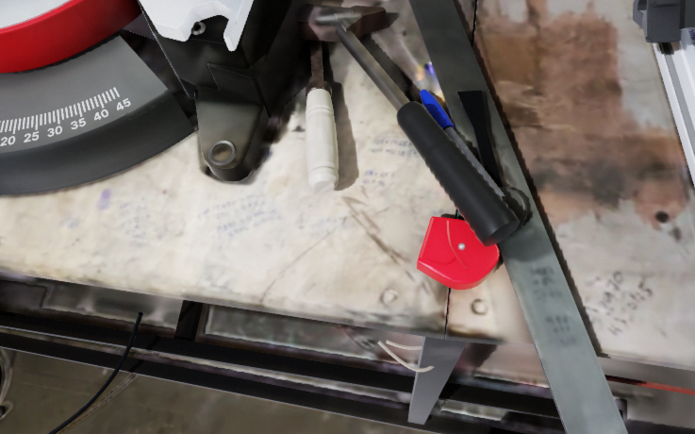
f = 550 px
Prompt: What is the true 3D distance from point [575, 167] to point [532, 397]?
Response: My estimate is 707 mm.

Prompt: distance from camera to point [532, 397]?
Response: I'd estimate 984 mm.

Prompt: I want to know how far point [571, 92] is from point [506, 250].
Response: Close to 151 mm.

